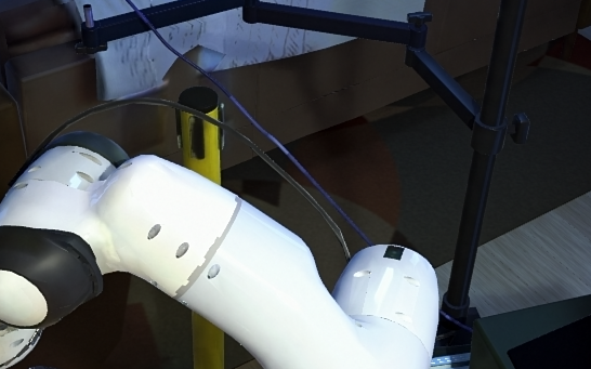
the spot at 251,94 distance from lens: 274 cm
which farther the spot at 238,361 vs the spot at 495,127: The spot at 238,361
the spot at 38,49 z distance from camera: 237 cm
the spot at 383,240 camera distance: 290 cm
